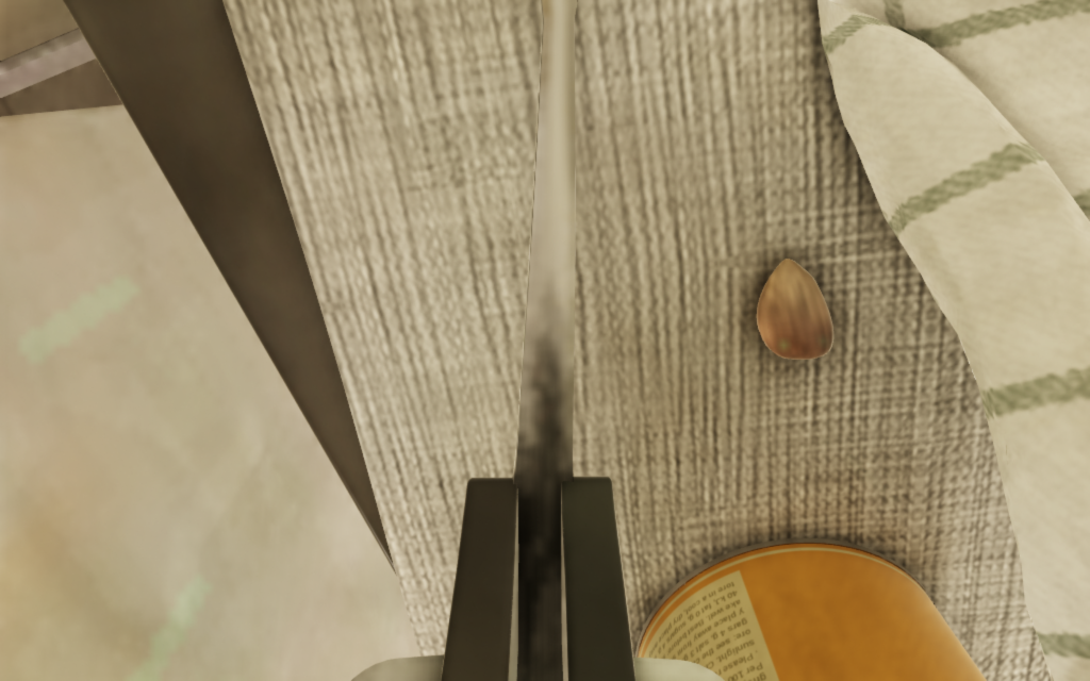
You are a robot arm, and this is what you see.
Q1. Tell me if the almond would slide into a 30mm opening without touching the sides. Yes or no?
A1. Yes.

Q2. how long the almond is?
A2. 22mm.

